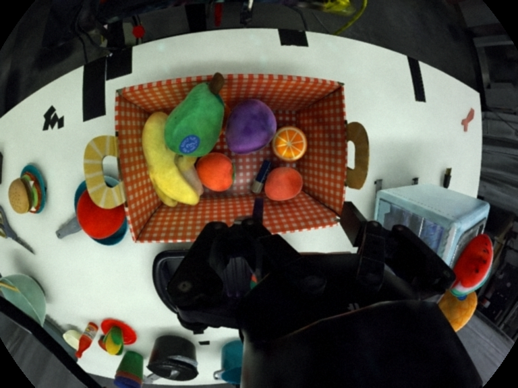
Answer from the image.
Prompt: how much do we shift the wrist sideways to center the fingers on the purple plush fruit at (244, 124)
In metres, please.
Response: Left 0.056m

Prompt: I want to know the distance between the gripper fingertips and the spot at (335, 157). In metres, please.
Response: 0.110m

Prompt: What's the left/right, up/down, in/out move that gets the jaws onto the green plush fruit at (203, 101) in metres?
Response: Left 0.087m, up 0.089m and forward 0.026m

